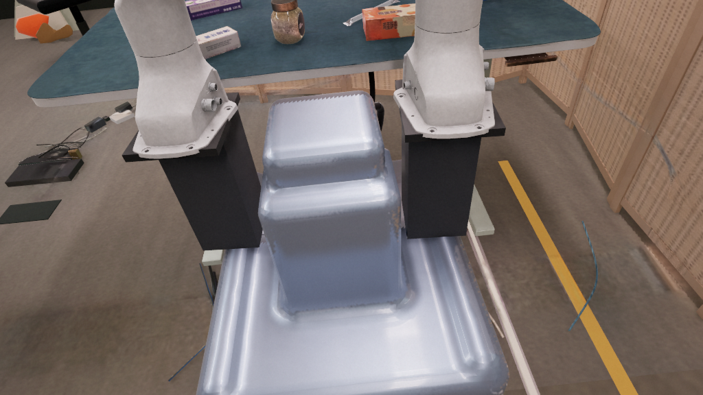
The depth of pixel <616, 158> exceeds that of the wafer box @ <390, 24> by 1.7 feet.
The depth of pixel <480, 210> exceeds that of pixel <237, 277> by 2.1 feet.
The depth of pixel <384, 89> exceeds that of pixel <699, 238> by 3.4 feet.
The depth of pixel <571, 125> exceeds that of the white toothpaste box @ <223, 38> by 3.0 feet.
The distance between the camera and pixel <279, 108> comes out to 2.6 feet.
